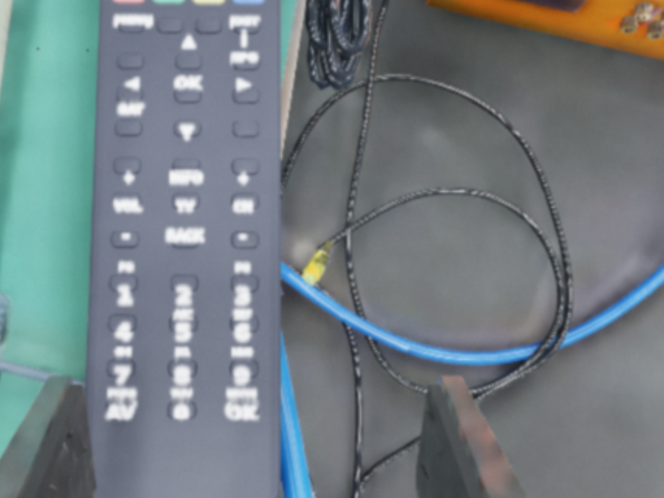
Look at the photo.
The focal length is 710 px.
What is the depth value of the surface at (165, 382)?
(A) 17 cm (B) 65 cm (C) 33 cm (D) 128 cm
(A)
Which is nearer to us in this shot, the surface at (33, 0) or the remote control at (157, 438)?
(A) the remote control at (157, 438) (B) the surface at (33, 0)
(A)
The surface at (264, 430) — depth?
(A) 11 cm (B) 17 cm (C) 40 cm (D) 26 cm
(B)
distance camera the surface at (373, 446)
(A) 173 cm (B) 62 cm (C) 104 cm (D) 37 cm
(D)
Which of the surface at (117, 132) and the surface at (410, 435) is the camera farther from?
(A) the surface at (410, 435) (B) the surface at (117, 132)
(A)
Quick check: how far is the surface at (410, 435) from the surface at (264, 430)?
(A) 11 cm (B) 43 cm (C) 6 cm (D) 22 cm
(D)
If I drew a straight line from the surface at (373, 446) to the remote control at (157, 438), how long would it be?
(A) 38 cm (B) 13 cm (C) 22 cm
(C)
